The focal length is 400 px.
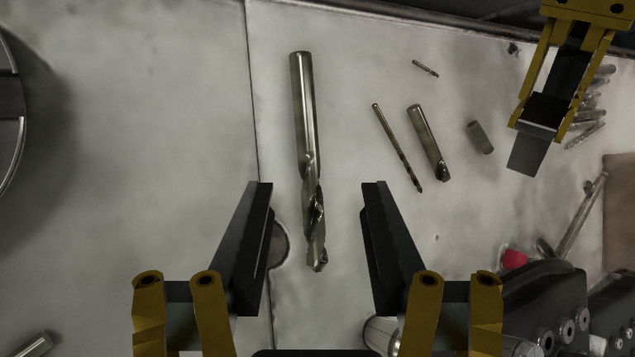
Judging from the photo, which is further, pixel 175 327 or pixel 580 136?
pixel 580 136

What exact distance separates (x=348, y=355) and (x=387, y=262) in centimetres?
7.9

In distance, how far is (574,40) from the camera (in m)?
0.221

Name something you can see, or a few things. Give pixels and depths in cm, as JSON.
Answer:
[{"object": "short steel rod", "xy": [489, 148], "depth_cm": 36.4}, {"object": "steel end mill", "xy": [423, 127], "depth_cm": 31.1}, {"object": "small red cap", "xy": [515, 259], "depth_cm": 38.9}, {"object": "tray collet", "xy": [565, 327], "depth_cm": 38.8}]

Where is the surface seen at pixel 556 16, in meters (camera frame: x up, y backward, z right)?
(0.081, -0.200, 0.119)

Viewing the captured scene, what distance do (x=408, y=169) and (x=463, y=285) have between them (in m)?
0.189

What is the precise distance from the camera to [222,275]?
13.6 cm

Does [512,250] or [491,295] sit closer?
[491,295]

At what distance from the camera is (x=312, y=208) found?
25.4 cm

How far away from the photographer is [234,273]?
13.8 cm

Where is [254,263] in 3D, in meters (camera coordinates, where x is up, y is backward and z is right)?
(-0.030, -0.143, -0.023)

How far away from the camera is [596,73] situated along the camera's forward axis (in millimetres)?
478

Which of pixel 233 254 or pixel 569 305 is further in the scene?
pixel 569 305

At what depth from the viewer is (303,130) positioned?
246mm

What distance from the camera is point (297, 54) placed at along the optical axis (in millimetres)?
242

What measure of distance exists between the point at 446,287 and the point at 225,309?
0.071 metres

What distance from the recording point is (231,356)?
0.102 m

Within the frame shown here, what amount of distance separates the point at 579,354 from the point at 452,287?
13.05 inches
